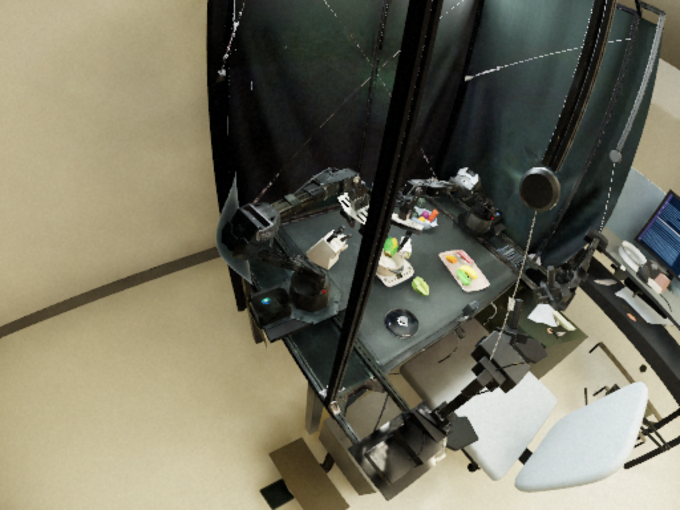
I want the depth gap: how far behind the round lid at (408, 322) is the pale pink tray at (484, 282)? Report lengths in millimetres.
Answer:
199
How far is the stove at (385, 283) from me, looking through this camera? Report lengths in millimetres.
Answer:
1052
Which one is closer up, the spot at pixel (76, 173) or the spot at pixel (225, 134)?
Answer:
spot at pixel (225, 134)
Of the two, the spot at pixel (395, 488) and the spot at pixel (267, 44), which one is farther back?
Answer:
spot at pixel (267, 44)
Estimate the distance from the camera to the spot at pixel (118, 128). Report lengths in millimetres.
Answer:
1170
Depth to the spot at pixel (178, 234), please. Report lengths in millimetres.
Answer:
1805
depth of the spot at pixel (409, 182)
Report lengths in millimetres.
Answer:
923
